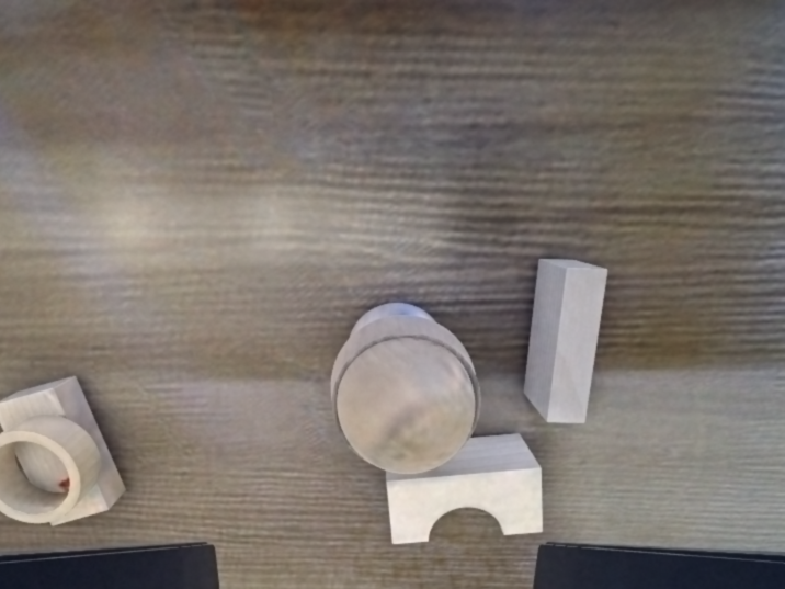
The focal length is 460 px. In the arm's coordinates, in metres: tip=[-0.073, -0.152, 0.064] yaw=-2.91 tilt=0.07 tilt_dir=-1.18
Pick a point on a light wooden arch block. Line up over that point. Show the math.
Light wooden arch block: at (484, 469)
Going straight down, the gripper lands at: (374, 450)
Offset right in the picture ≈ 0.044 m
Offset up in the picture ≈ -0.035 m
Picture right, in the arm's axes = (cos(yaw), sin(yaw)) = (cos(-2.91), sin(-2.91)) = (-0.973, -0.230)
Picture up, in the arm's axes = (-sin(yaw), cos(yaw)) = (0.230, -0.973)
Move = offset right × picture right + offset up × picture up = 0.044 × (-0.973, -0.230) + (-0.035) × (0.230, -0.973) = (-0.051, 0.024) m
Target = tip + move = (-0.073, -0.152) + (-0.051, 0.024) = (-0.124, -0.128) m
Distance to move = √((-0.051)² + 0.024²) = 0.056 m
Already lined up (within 0.02 m)? 0.056 ≥ 0.02, so no
